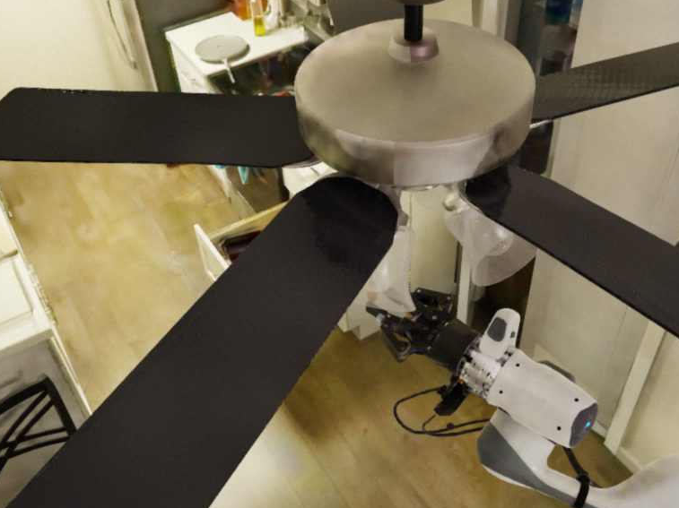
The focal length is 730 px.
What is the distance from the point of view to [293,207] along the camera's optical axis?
849 millimetres

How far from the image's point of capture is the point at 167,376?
70.1 cm

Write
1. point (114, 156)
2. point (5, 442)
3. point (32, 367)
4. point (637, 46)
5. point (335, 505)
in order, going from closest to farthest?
point (114, 156) → point (637, 46) → point (5, 442) → point (32, 367) → point (335, 505)

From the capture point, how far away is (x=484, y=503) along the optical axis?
2848 millimetres

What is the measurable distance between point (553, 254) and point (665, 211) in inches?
67.01

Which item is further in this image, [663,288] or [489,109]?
[489,109]

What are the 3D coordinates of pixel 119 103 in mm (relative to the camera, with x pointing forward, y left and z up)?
(1073, 322, 221)

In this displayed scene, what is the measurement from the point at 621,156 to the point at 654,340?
650 millimetres

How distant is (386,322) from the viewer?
109.6cm

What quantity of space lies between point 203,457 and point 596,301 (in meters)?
2.358

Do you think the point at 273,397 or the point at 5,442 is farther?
the point at 5,442

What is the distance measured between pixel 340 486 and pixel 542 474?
200.4 cm

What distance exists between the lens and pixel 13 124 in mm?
1081

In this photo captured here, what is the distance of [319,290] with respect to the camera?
0.781 metres

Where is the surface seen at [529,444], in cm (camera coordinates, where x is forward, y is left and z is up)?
(104.5, -27.2, -27.3)

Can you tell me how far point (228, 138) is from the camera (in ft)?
3.271

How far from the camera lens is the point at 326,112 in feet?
2.731

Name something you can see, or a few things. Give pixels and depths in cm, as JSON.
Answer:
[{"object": "chair", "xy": [34, 386], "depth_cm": 231.2}, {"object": "ceiling fan blades", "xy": [176, 444], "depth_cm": 66.0}]
